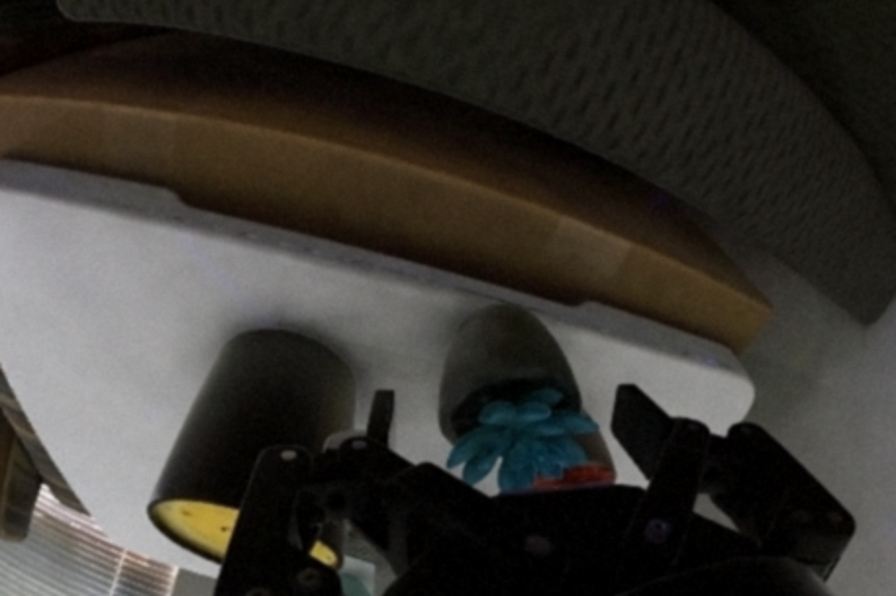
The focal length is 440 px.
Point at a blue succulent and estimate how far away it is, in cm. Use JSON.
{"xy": [526, 371], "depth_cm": 15.9}
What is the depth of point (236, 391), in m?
0.17
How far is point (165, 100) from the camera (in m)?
0.19
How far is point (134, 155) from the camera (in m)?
0.19
